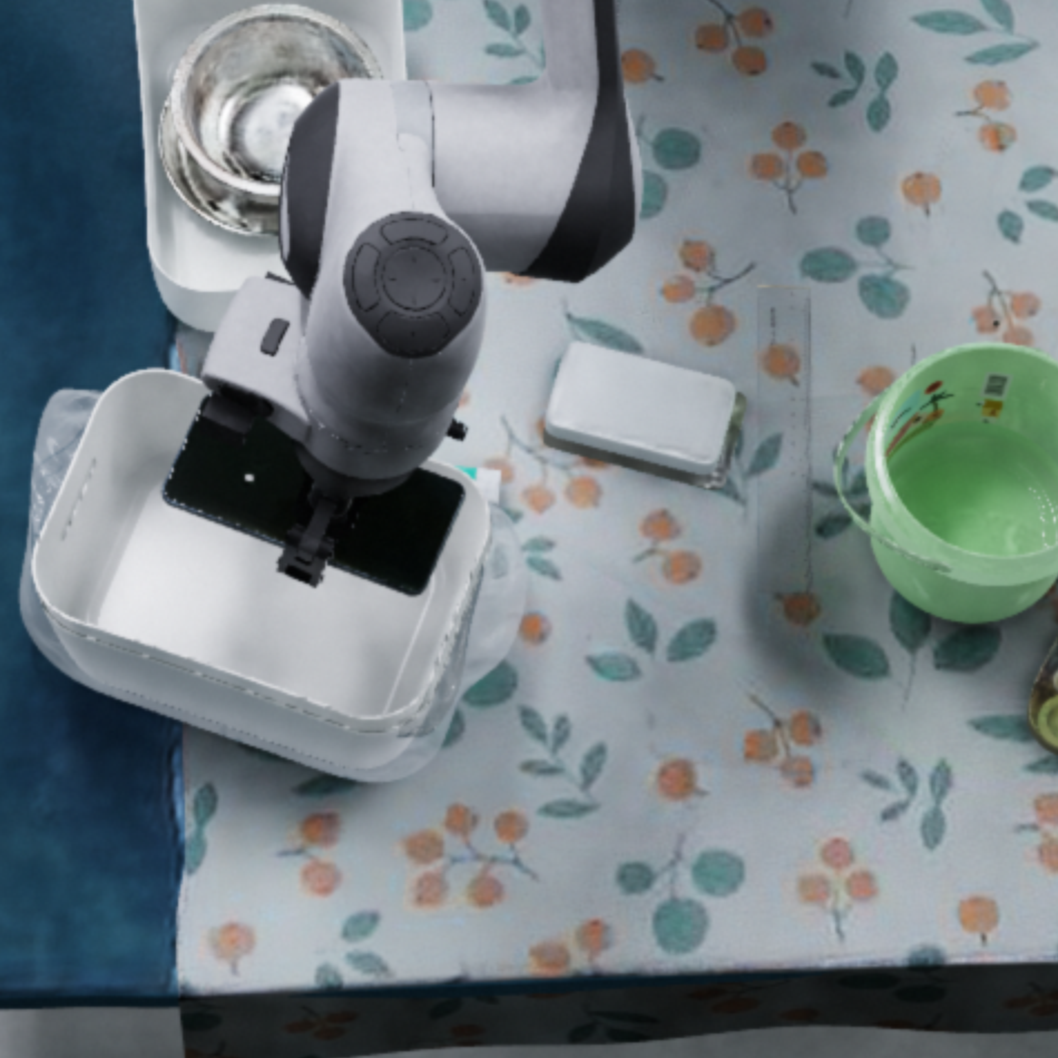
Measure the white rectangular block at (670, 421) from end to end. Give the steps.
Physical size ≈ 11.6 cm
Edge pixels: (552, 390), (736, 439)
Size in pixels = sqrt((736 - 552)^2 + (439 - 390)^2) = 190 px
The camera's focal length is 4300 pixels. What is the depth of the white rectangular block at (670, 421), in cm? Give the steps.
Distance from the camera = focal length * physical size / size in pixels = 4300 * 11.6 / 190 = 262.5 cm
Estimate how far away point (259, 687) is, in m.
2.431
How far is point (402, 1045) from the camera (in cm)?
257.8
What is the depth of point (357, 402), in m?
2.159
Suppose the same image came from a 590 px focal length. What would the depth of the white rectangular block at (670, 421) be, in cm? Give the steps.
Distance from the camera = focal length * physical size / size in pixels = 590 * 11.6 / 190 = 36.0 cm
